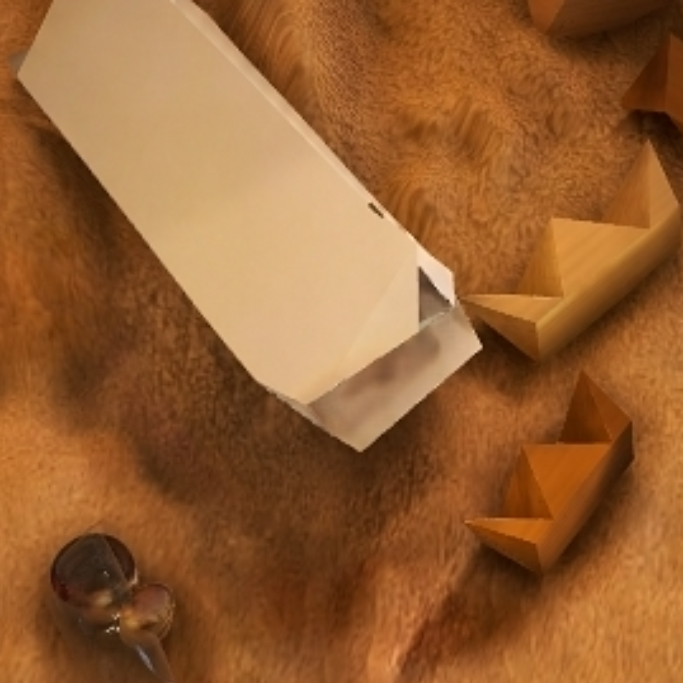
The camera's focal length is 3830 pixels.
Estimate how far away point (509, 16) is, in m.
1.15
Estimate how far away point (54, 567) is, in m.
1.05
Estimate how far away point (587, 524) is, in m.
1.07
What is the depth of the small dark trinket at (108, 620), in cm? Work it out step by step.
Physical span ~ 3.3 cm
Edges: (66, 643), (170, 589)
Apparent span = sqrt((170 - 66)**2 + (643 - 589)**2) = 117 px
Distance from the camera = focal length * physical span / apparent span = 3830 * 3.3 / 117 = 108.0 cm
